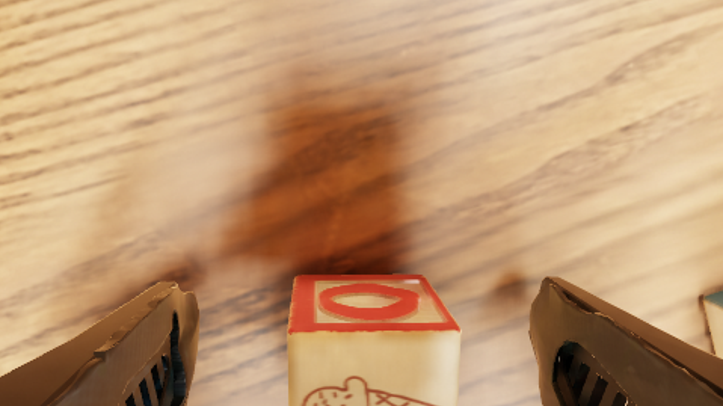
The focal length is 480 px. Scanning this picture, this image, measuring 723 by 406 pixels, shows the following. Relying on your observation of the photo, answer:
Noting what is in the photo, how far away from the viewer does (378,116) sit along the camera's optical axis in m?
0.105

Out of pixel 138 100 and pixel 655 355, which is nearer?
pixel 655 355

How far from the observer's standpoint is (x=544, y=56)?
0.348 ft

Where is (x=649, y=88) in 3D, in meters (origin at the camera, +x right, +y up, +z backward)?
(0.062, 0.025, -0.109)

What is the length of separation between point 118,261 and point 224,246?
2.4 cm

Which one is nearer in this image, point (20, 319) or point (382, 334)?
point (382, 334)

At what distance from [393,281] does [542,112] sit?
0.049m

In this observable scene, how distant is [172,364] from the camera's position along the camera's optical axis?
0.290 ft

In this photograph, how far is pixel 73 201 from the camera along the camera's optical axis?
10.1 cm

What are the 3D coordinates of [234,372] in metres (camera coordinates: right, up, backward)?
(-0.030, -0.040, -0.112)

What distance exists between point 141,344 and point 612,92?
4.13 inches

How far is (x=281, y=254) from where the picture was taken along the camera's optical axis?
0.108 meters

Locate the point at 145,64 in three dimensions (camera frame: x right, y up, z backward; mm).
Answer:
(-46, 29, -98)

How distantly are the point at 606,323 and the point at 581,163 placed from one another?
0.144 ft

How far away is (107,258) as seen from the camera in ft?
0.342

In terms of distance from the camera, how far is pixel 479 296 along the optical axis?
114mm

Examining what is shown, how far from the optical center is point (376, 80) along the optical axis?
4.07 inches

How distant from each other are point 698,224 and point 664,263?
1.1 cm

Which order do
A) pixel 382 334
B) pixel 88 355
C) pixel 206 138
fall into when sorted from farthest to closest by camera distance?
pixel 206 138
pixel 382 334
pixel 88 355

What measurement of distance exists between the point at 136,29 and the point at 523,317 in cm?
10.7

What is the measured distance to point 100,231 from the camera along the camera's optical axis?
0.103m

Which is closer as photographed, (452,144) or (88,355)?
(88,355)

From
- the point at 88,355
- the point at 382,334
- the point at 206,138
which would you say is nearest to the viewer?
the point at 88,355
